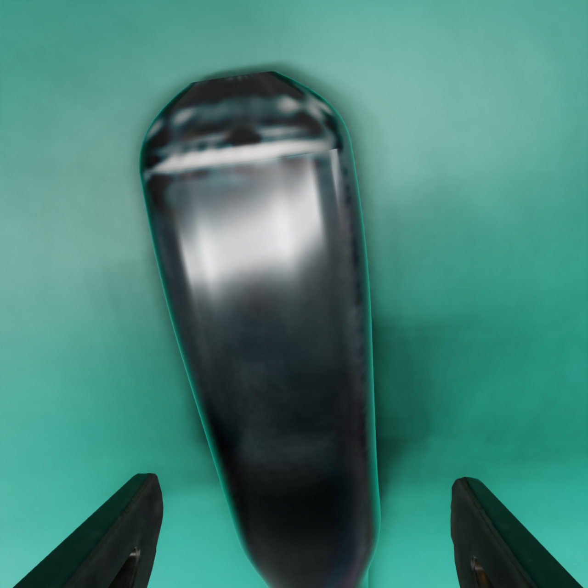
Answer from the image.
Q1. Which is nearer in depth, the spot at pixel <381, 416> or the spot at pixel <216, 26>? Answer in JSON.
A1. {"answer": "spot at pixel <216, 26>"}

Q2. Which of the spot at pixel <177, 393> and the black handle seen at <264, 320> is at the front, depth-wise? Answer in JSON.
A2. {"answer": "black handle seen at <264, 320>"}

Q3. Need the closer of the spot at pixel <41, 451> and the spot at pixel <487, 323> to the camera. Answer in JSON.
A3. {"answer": "spot at pixel <487, 323>"}

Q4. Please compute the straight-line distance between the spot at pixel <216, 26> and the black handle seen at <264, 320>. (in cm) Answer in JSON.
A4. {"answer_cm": 5.1}

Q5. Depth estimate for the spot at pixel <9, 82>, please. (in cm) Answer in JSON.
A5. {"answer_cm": 7.3}

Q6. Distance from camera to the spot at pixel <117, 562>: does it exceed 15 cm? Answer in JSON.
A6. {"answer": false}

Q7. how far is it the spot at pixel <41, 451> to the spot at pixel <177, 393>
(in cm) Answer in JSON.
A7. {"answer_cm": 4.9}

